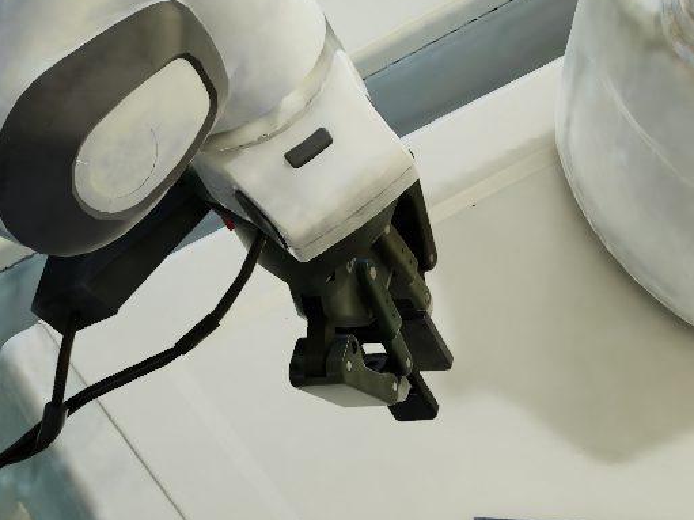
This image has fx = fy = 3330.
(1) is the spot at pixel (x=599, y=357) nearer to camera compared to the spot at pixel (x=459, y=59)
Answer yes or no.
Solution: yes
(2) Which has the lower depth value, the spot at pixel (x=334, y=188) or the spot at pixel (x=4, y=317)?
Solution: the spot at pixel (x=334, y=188)
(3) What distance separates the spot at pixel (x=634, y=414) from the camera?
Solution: 5.7 feet
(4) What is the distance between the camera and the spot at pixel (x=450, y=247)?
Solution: 5.8 feet
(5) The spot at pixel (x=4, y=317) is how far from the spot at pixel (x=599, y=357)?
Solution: 1.2 feet
